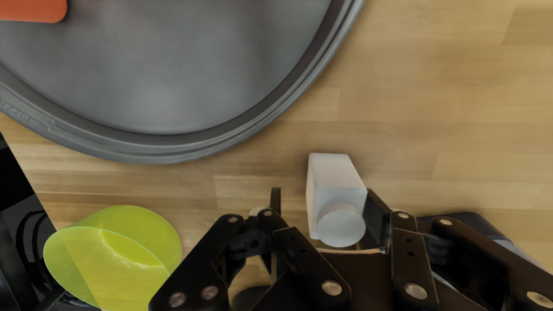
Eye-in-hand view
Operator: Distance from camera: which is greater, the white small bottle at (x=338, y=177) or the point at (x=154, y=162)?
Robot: point at (x=154, y=162)
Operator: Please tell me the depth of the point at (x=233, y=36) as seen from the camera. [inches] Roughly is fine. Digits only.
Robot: 6
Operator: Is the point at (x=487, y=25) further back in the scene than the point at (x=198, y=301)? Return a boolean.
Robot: true
